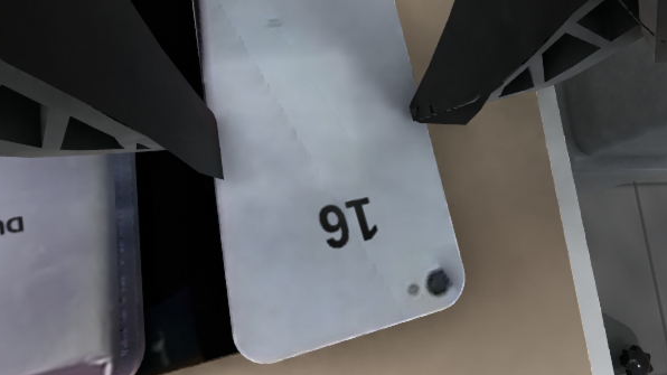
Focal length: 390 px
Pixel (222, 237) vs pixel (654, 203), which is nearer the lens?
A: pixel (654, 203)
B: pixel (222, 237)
B: pixel (222, 237)
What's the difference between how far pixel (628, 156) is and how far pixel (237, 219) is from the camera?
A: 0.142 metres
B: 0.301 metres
A: 0.142 metres
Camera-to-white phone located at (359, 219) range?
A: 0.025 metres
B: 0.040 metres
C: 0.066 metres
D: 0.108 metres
D: 0.108 metres
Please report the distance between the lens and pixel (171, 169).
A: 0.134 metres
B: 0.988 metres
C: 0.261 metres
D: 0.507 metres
A: 0.134 metres
